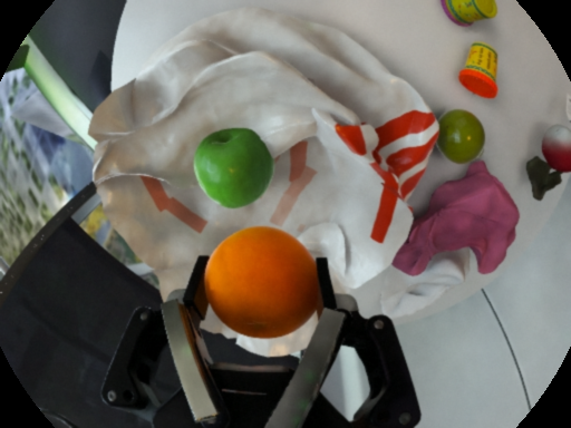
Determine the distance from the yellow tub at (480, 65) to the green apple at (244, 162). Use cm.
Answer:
27.5 centimetres.
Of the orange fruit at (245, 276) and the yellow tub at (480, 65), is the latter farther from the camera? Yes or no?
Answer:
Yes.
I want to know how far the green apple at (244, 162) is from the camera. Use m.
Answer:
0.170 metres.
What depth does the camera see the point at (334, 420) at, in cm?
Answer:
5.5 centimetres.
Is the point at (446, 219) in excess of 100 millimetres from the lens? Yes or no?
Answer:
Yes.
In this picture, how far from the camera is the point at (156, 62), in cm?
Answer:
10.9 centimetres.
